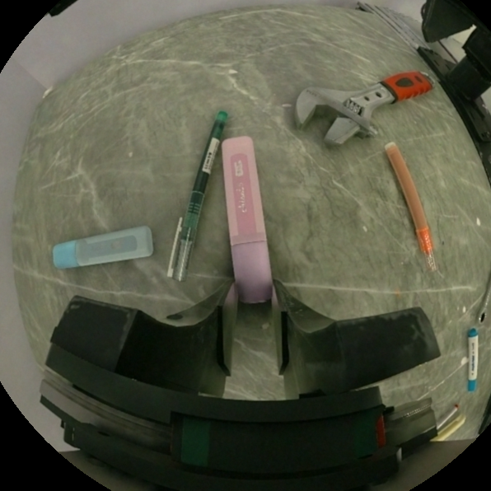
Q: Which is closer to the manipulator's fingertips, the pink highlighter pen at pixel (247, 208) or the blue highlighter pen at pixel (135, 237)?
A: the pink highlighter pen
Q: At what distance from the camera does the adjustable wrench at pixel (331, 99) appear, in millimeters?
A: 151 millimetres
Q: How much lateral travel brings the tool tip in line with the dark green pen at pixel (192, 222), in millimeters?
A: 45 millimetres left
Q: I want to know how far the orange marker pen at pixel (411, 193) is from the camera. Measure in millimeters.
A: 146 millimetres
